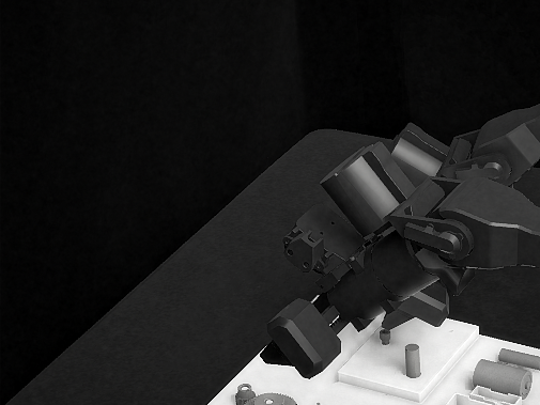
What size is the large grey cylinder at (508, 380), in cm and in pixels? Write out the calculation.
Physical size ≈ 6.5 cm
Edge pixels: (473, 371), (531, 386)
Apparent size = √((531 − 473)² + (386 − 371)²) = 60 px
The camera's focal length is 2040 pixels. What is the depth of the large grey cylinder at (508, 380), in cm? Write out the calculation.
Depth = focal length × physical size / apparent size = 2040 × 6.5 / 60 = 221.0 cm
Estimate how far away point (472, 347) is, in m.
2.34
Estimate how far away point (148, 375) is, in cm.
234.4
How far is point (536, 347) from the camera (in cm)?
234.6
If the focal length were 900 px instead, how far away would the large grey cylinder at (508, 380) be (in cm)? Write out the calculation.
Depth = focal length × physical size / apparent size = 900 × 6.5 / 60 = 97.5 cm
